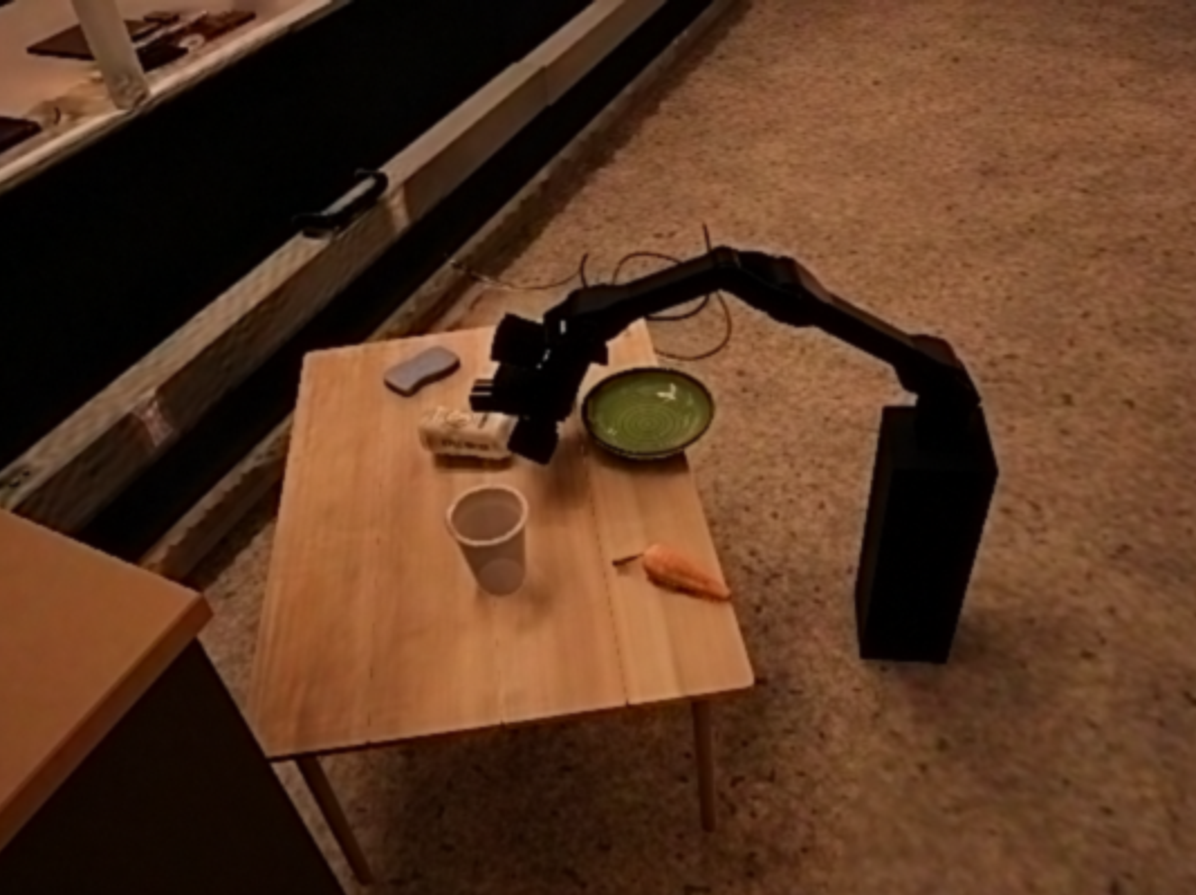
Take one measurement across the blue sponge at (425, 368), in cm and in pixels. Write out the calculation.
Real span ≈ 12.6 cm
Endpoints: (389, 387), (456, 354)
Apparent span = sqrt((456 - 389)^2 + (387 - 354)^2) = 75 px
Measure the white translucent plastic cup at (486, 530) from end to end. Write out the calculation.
Real span ≈ 14.2 cm
Endpoints: (486, 484), (486, 594)
Apparent span = 594 - 484 = 110 px
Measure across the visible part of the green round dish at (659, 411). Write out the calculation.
Real span ≈ 19.6 cm
Endpoints: (581, 411), (713, 411)
Apparent span = 713 - 581 = 132 px
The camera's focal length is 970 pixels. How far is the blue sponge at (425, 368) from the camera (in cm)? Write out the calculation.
Depth = focal length * real span / apparent span = 970 * 12.6 / 75 = 163.0 cm
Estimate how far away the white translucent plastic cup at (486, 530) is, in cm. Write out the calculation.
Depth = focal length * real span / apparent span = 970 * 14.2 / 110 = 125.2 cm
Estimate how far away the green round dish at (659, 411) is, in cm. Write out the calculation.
Depth = focal length * real span / apparent span = 970 * 19.6 / 132 = 144.0 cm
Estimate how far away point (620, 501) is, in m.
1.36
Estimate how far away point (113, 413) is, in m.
1.63
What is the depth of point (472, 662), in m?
1.19
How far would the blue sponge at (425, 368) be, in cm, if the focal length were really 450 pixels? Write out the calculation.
Depth = focal length * real span / apparent span = 450 * 12.6 / 75 = 75.6 cm
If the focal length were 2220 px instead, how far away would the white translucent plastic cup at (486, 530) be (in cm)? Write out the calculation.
Depth = focal length * real span / apparent span = 2220 * 14.2 / 110 = 286.6 cm
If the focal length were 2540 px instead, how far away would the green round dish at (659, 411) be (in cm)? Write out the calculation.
Depth = focal length * real span / apparent span = 2540 * 19.6 / 132 = 377.2 cm
